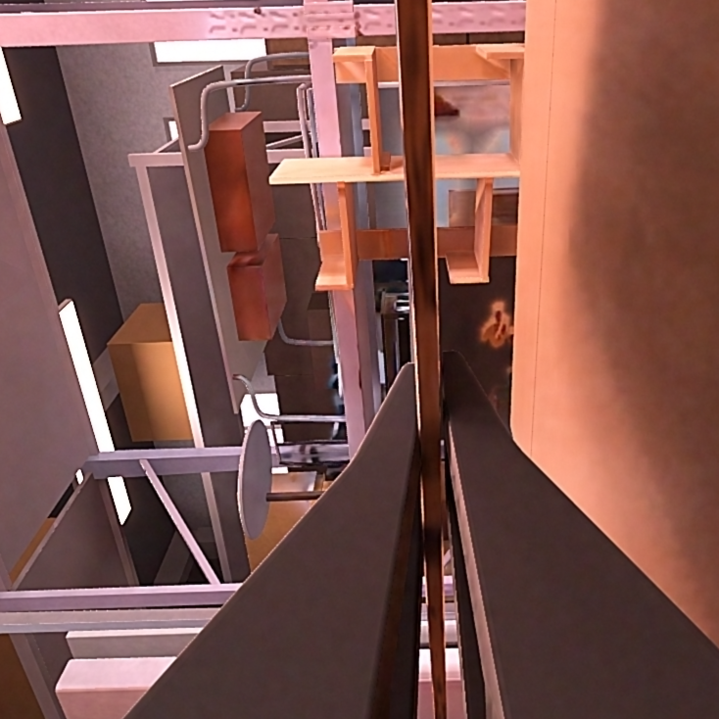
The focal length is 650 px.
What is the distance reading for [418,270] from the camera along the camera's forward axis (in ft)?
0.23

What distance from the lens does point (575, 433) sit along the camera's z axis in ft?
1.32

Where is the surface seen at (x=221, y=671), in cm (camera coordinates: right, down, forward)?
(-1.0, 2.4, 5.5)

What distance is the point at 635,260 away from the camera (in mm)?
272

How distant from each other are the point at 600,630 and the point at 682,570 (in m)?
0.23

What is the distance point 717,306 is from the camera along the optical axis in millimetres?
198

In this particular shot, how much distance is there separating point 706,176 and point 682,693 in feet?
0.65

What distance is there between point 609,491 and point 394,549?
0.30 m

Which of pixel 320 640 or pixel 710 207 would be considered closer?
pixel 320 640

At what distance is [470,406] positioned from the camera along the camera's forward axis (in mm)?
89

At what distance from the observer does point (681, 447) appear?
236mm

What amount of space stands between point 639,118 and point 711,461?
0.14m

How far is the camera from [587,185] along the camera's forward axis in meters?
0.34

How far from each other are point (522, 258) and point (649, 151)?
0.33m

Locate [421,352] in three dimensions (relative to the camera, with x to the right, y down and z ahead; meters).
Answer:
(0.008, -0.001, 0.080)

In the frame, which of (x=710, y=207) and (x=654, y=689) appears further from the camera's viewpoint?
(x=710, y=207)

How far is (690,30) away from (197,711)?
239mm

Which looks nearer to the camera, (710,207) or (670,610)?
(670,610)

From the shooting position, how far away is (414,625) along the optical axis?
0.10 meters

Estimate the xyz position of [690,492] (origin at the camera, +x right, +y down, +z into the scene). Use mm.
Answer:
(121, 48, 231)

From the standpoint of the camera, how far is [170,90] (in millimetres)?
1805
